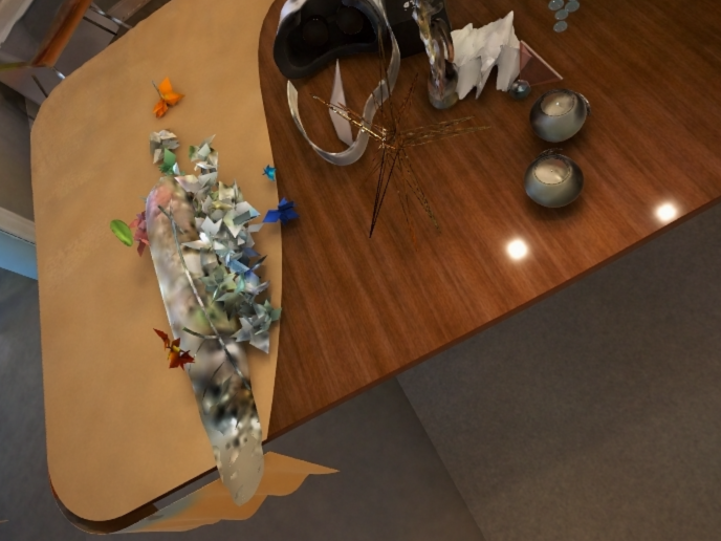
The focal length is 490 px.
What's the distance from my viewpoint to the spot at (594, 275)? approx. 1320 millimeters
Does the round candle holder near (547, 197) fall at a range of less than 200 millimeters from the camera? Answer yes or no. no
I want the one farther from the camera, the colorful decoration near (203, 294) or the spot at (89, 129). the spot at (89, 129)
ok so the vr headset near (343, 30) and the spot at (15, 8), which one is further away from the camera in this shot the spot at (15, 8)
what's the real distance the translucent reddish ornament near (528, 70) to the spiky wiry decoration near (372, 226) approx. 309 millimeters
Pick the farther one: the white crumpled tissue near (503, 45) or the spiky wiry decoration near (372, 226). the white crumpled tissue
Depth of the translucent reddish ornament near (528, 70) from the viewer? approx. 630 millimeters
